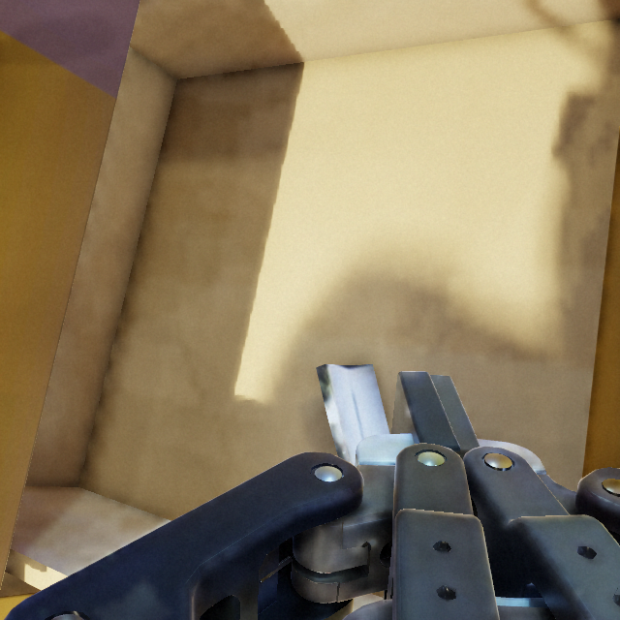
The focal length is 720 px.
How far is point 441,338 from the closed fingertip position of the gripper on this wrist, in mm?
216

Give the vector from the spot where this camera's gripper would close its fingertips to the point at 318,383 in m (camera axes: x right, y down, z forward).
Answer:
(-0.021, 0.018, 0.248)

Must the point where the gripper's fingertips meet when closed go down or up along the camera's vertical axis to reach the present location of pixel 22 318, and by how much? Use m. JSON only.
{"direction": "up", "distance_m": 0.021}

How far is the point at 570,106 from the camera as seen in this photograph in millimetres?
372

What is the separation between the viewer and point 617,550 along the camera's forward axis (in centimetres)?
9.5

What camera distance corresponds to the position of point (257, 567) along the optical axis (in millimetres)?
102

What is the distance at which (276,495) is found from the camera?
0.361 ft

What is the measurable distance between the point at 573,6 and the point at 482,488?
0.326 m

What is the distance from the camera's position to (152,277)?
1.691 ft

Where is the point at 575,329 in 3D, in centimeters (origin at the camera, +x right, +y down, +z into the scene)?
(12.6, 0.9, 34.4)

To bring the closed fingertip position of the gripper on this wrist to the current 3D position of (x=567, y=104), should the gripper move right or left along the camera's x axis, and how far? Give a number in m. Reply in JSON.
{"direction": "right", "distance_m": 0.107}

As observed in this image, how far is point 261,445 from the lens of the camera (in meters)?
0.430

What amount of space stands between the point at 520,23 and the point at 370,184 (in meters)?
0.118

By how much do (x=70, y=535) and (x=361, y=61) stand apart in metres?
0.323

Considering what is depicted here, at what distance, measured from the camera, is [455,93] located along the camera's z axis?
0.411 metres

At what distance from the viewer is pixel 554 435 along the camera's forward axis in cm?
33.8

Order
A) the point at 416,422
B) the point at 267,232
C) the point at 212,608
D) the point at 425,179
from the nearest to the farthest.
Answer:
the point at 212,608, the point at 416,422, the point at 425,179, the point at 267,232

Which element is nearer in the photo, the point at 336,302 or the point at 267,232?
the point at 336,302

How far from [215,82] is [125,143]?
79mm

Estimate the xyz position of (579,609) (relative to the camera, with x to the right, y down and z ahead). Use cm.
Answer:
(3.1, 3.5, 8.4)

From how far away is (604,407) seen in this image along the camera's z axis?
0.598 ft

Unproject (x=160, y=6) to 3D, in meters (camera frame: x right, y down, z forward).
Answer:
(-0.092, -0.187, 0.446)

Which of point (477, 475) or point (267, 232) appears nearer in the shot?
point (477, 475)

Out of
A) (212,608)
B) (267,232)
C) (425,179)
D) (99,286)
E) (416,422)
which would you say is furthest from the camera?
(99,286)

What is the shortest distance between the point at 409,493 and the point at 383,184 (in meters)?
0.330

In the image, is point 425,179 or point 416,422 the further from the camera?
point 425,179

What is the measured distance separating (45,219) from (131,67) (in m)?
0.269
